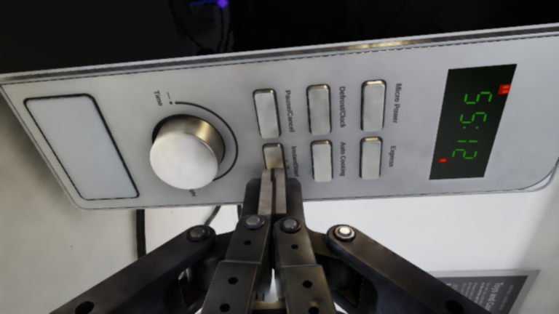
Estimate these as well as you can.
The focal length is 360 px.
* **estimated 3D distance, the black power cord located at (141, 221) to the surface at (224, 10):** 208 mm
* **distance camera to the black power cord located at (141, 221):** 285 mm
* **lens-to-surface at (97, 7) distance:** 130 mm
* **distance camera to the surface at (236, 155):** 167 mm
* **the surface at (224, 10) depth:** 128 mm
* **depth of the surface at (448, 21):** 126 mm
